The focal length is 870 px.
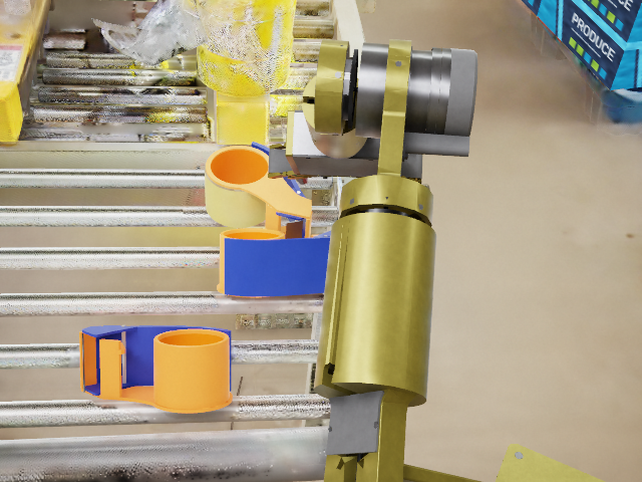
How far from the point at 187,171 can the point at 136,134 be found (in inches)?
11.68

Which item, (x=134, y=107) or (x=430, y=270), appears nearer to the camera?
(x=430, y=270)

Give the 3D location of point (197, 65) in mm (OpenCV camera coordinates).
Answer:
(-160, -226, 1122)

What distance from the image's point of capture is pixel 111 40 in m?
1.007

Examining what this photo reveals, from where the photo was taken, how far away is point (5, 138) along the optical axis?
3.616 feet

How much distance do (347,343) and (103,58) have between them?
92.8cm

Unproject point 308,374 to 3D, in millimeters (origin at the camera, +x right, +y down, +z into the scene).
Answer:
(-22, 232, 1518)

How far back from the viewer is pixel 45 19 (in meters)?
1.311

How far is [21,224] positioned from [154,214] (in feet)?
0.508

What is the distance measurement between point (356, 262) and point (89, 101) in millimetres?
828

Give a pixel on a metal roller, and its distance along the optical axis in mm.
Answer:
[102, 257], 978 mm

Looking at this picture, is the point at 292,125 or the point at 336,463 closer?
the point at 336,463

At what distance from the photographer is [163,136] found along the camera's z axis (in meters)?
1.355

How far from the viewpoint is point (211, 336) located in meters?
0.863

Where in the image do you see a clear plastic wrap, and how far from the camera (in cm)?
(148,43), 101.9 cm

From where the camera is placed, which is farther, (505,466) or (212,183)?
(505,466)

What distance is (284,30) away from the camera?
106.1cm

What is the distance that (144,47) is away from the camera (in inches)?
40.12

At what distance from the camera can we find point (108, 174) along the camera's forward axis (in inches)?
42.46
